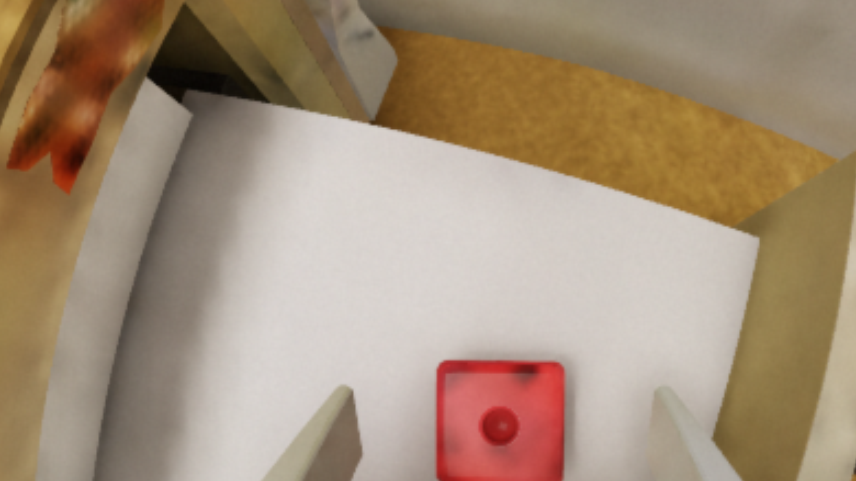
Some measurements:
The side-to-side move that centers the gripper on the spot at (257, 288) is 8.8 centimeters to the left.
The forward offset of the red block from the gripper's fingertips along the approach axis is 2.2 centimeters.
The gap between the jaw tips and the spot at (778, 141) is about 29.2 centimeters.
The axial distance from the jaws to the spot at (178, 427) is 5.0 centimeters.
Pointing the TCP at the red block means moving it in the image down.
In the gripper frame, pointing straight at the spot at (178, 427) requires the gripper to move down.
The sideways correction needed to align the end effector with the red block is 0.6 centimeters to the left.
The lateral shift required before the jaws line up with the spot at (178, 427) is 12.2 centimeters to the left.
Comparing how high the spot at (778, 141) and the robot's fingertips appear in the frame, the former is higher.
